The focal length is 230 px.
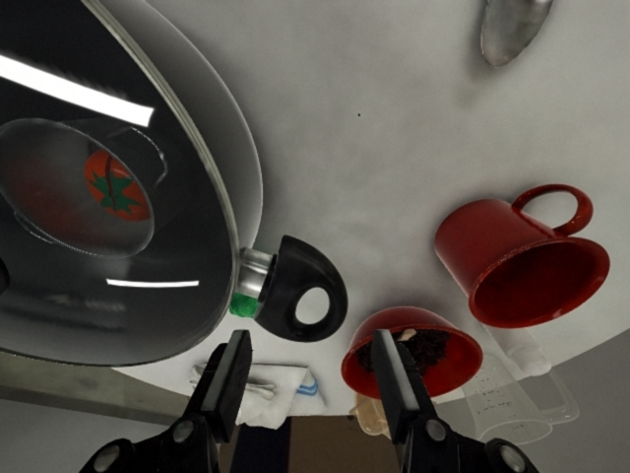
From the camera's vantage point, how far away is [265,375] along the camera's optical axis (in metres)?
0.38

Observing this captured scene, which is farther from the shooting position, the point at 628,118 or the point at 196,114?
the point at 628,118

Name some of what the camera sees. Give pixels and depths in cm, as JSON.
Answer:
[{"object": "red bowl", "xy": [449, 369], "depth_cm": 30.1}, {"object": "red mug", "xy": [497, 261], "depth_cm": 15.7}]

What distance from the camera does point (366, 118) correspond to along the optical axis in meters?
0.18

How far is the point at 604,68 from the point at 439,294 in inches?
9.15

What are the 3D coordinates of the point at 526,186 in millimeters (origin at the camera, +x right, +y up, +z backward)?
(194, 46, -211)

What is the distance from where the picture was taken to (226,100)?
13.6 cm

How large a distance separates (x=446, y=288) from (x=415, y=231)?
0.10 meters

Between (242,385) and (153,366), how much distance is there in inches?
15.88

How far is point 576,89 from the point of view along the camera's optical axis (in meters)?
0.17

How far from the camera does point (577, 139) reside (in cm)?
18.9

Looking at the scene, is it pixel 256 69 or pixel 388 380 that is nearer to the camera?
pixel 388 380

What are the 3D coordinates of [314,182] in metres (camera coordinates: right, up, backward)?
(0.000, 0.050, -0.213)

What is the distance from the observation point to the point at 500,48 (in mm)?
146

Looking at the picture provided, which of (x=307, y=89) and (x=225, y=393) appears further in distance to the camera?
(x=307, y=89)

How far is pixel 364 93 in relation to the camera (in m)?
0.17

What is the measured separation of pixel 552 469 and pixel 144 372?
800 mm

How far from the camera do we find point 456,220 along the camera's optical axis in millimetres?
212
